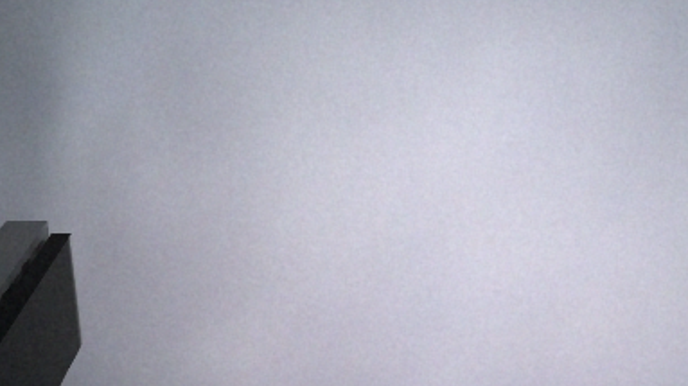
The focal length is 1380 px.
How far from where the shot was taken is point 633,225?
20.82 inches

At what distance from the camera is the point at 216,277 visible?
475 millimetres

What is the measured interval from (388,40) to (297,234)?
74 mm

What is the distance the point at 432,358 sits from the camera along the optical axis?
51.8 cm

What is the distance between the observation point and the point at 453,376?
52.2 centimetres

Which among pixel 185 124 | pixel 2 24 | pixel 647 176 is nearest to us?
pixel 2 24

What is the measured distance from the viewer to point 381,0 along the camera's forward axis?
0.462 m

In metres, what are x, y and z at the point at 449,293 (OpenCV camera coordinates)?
(0.039, 0.037, 0.510)

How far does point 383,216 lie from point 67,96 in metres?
0.120

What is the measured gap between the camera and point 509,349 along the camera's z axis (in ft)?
1.731

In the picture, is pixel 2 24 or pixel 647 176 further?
pixel 647 176

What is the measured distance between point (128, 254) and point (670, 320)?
0.225m

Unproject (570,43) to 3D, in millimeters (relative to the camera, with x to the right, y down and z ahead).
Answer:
(81, -54, 493)

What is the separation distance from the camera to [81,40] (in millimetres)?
431

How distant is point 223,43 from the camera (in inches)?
17.66

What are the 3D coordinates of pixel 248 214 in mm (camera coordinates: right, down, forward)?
(-32, 7, 471)

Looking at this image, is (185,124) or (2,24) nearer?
(2,24)

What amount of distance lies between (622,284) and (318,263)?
0.130 m

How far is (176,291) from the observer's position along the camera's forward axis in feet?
1.550

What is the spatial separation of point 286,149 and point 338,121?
2.0cm

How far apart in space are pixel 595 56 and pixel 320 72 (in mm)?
106

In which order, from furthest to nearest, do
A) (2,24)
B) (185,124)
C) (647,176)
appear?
(647,176), (185,124), (2,24)
